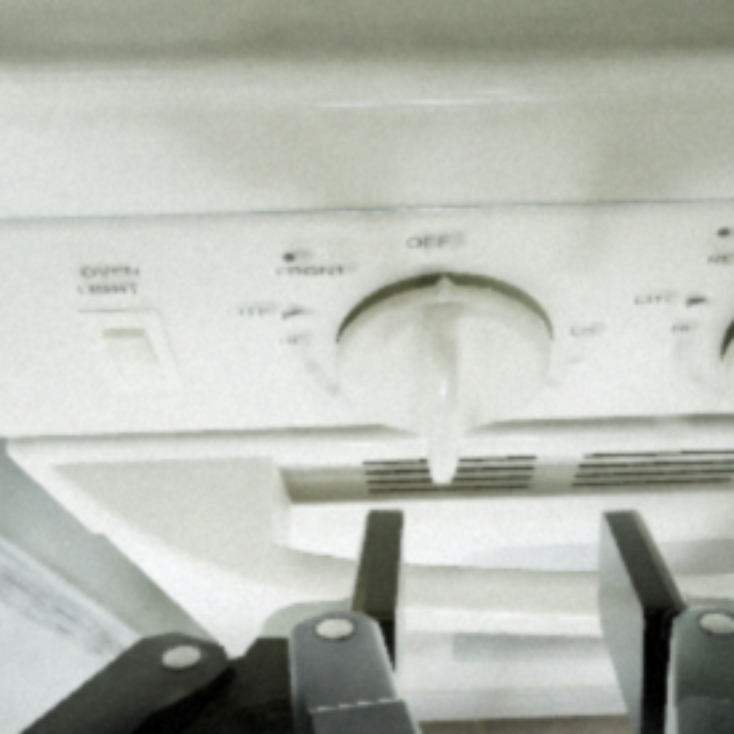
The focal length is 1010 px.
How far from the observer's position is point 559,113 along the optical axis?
0.584 ft

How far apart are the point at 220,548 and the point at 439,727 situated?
2.597ft

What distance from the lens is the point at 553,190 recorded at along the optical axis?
19.5cm

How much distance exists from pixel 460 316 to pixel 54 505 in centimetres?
25.6

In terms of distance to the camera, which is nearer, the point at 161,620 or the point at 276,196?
the point at 276,196

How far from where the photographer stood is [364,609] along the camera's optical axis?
0.14 meters

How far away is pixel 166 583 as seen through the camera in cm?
42.9

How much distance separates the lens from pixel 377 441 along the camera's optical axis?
0.28 metres

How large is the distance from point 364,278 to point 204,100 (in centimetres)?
5.6

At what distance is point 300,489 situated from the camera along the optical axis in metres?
0.31

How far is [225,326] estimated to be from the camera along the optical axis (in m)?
0.23

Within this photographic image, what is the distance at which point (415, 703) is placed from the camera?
827 mm

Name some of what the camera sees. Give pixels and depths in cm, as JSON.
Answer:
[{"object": "burner knob", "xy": [428, 380], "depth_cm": 21.0}]

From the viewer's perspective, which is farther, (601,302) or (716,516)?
(716,516)

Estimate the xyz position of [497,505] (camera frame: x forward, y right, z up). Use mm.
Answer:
(332, 43, -45)

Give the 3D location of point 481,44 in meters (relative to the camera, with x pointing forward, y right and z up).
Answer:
(0.178, 0.021, 0.058)

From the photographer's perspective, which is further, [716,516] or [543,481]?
[716,516]

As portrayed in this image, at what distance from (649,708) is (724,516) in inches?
9.10
